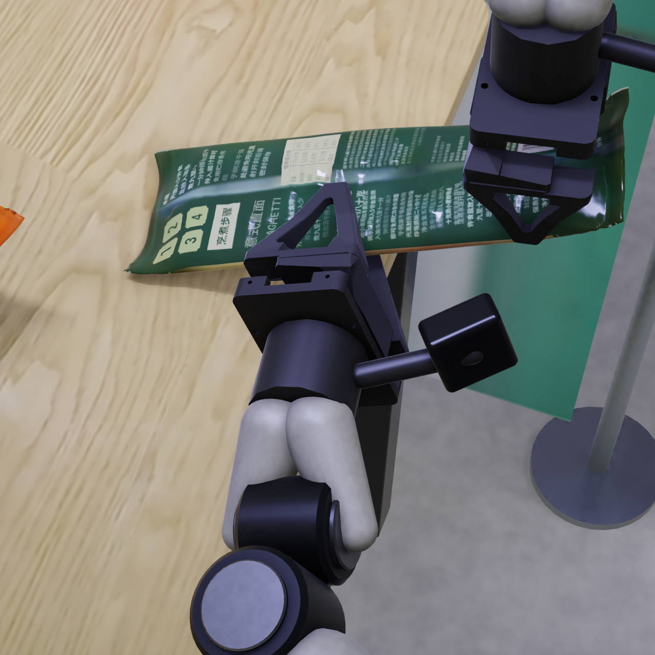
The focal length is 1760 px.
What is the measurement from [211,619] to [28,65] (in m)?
0.46

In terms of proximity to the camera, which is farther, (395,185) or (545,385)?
(545,385)

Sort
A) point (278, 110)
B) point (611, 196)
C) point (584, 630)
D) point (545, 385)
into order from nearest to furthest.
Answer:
point (611, 196) → point (278, 110) → point (545, 385) → point (584, 630)

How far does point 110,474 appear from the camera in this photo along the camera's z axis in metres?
1.01

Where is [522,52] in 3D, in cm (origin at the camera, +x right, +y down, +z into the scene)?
(9.8, -13.8, 88.4)

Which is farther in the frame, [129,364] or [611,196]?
[129,364]

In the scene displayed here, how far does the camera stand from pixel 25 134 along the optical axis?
114.0 centimetres

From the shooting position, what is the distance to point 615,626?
1.76m

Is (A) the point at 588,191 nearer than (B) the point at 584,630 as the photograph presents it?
Yes

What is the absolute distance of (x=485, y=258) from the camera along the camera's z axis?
1.47 meters

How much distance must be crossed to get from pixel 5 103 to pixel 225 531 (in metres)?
0.37

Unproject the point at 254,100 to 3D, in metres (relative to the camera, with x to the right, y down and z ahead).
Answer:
(-0.048, -0.149, 1.159)

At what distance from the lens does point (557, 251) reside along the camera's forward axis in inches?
56.25

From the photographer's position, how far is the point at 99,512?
994 mm

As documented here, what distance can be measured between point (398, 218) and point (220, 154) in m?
0.14

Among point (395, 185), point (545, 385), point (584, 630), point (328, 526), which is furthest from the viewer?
point (584, 630)

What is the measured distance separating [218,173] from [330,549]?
28.1cm

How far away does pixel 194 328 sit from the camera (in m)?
1.06

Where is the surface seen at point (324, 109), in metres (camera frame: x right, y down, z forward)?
(-0.002, -0.143, 1.156)

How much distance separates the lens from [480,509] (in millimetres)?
1826

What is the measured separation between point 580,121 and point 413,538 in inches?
37.80

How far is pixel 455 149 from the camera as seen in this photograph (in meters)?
1.02

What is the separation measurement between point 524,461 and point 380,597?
0.22 m
